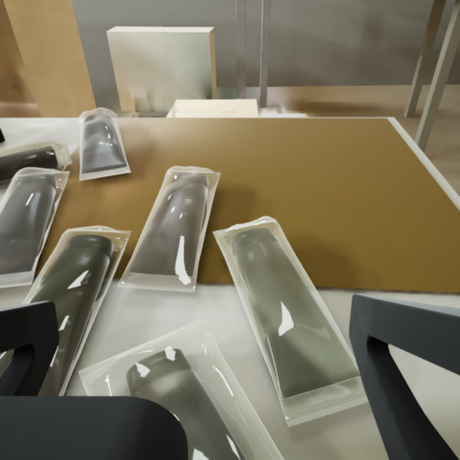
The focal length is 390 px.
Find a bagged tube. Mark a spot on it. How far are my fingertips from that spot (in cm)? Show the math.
Where the fingertips would meet: pixel (202, 318), depth ~ 11.8 cm
Bagged tube: pixel (306, 391), depth ~ 22.7 cm
Forward = object depth - fingertip depth = 22.7 - 11.8 = 10.9 cm
Right of the fingertips ~ 5.3 cm
Down from the fingertips ~ 6.7 cm
Straight-line distance = sqrt(forward**2 + right**2 + down**2) = sqrt(10.9**2 + 5.3**2 + 6.7**2) = 13.8 cm
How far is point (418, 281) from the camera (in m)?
0.306
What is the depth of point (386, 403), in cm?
9.2
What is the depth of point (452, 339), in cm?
6.7
